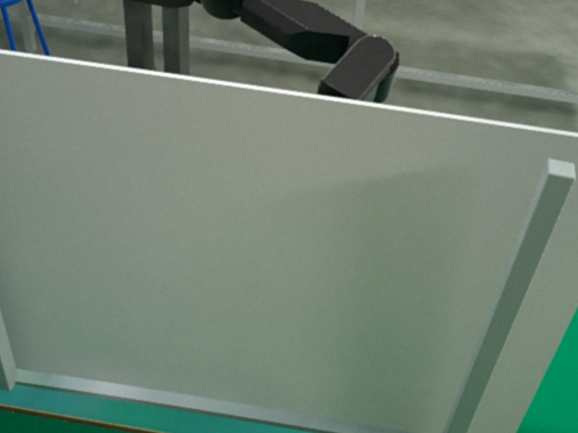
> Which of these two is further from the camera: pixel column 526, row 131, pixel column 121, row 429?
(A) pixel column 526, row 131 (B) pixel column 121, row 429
B
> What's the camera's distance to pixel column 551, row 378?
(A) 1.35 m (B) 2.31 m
A
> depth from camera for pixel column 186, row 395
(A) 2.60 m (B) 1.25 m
B
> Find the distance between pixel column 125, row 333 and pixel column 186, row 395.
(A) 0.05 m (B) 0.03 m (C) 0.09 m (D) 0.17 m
D
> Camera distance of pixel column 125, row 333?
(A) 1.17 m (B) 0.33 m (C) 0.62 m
A
